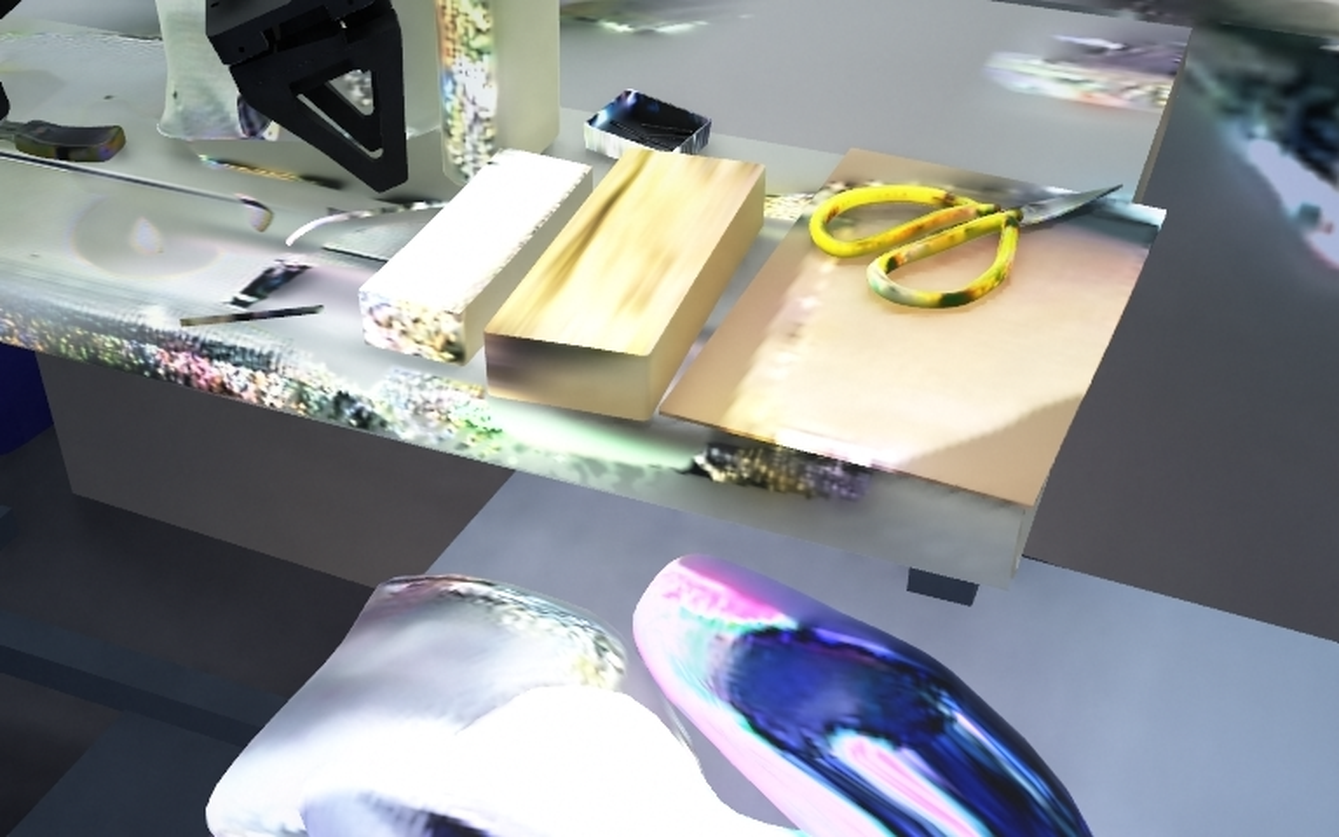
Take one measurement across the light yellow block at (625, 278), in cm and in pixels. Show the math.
Actual size ≈ 7.7 cm
Endpoints: (556, 238), (704, 325)
Size in pixels = √((704 − 556)² + (325 − 238)²) = 172 px
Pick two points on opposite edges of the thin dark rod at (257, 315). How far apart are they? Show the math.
Actual size ≈ 6.4 cm
Endpoints: (179, 323), (324, 309)
Size in pixels = √((324 − 179)² + (323 − 309)²) = 146 px
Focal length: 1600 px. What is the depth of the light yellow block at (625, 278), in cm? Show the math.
Depth = focal length × actual size ÷ size in pixels = 1600 × 7.7 ÷ 172 = 71.6 cm
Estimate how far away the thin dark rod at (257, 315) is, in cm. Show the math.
Depth = focal length × actual size ÷ size in pixels = 1600 × 6.4 ÷ 146 = 70.1 cm
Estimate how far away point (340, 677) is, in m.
0.710
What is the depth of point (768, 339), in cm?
71.0
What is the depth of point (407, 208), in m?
0.814
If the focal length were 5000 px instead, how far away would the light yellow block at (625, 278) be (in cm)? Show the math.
Depth = focal length × actual size ÷ size in pixels = 5000 × 7.7 ÷ 172 = 223.8 cm
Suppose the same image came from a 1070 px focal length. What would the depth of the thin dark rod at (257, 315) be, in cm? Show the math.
Depth = focal length × actual size ÷ size in pixels = 1070 × 6.4 ÷ 146 = 46.9 cm
